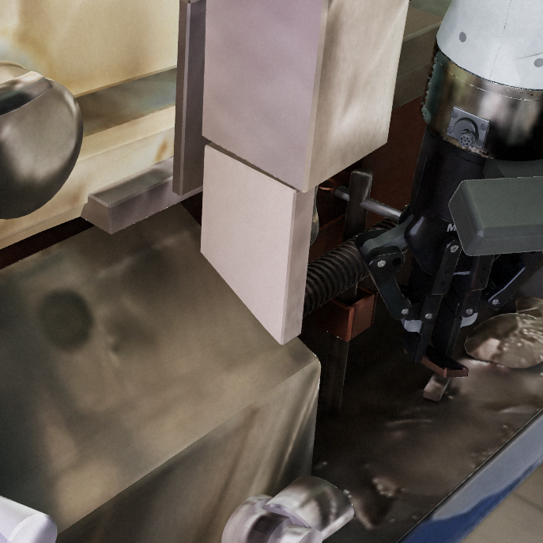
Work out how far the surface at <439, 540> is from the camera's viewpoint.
80 cm
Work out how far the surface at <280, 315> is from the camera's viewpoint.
65 cm
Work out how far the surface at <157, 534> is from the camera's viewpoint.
60 cm
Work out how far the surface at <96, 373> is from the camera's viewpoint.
60 cm
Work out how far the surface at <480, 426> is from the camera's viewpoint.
96 cm
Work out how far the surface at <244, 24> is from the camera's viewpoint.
59 cm
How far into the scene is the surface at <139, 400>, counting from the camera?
60 cm
